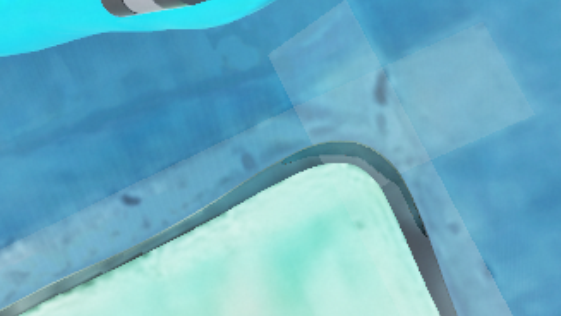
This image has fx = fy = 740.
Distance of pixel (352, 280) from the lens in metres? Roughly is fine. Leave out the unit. 0.37
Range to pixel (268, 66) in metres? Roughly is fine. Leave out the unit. 0.37
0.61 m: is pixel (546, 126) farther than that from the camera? No
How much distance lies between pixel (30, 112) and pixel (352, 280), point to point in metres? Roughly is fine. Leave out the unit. 0.20
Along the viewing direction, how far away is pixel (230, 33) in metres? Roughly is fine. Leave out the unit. 0.38
